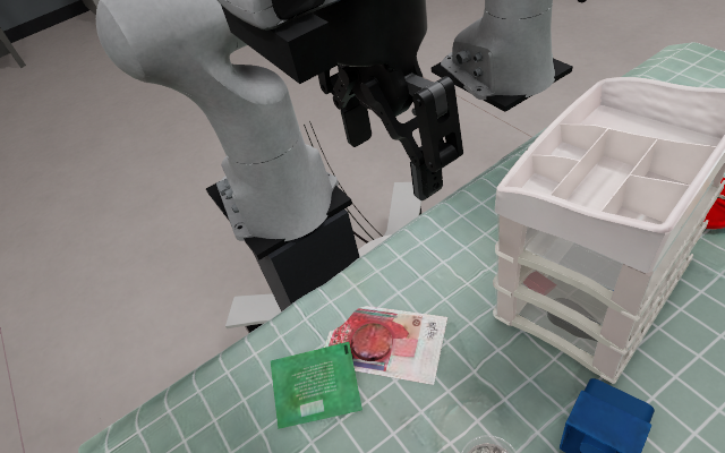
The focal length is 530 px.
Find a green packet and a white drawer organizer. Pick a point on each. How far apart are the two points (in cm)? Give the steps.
Green packet: at (325, 384), depth ≈ 62.2 cm
White drawer organizer: at (610, 194), depth ≈ 50.8 cm
Offset across the image ≈ 35.4 cm
Depth offset = 62.2 − 50.8 = 11.4 cm
Distance = √(offset across the image² + depth offset²) = √(35.4² + 11.4²) = 37.2 cm
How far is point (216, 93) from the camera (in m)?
0.620
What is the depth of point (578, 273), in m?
0.510
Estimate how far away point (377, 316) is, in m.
0.682
